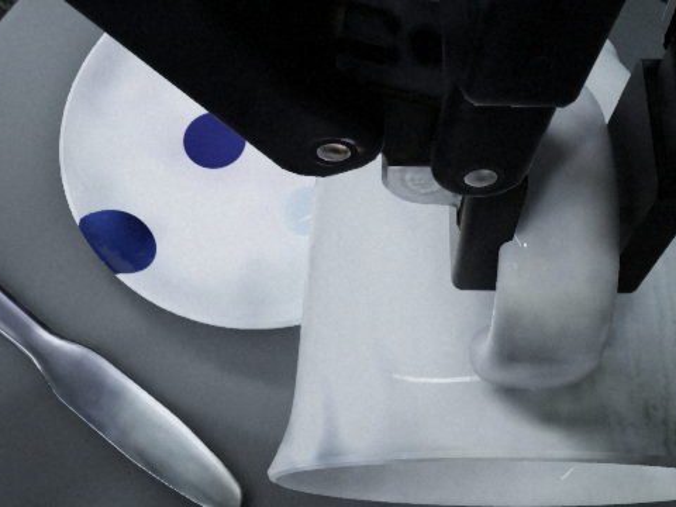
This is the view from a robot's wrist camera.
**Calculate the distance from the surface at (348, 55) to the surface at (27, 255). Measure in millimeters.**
264 millimetres

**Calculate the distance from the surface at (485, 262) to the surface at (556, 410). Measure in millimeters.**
31 millimetres

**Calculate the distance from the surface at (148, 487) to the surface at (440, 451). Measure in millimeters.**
189 millimetres

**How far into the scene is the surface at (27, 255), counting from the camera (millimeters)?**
353 millimetres

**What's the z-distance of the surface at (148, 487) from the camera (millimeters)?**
327 millimetres

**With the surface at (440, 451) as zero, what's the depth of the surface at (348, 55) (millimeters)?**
-46 millimetres

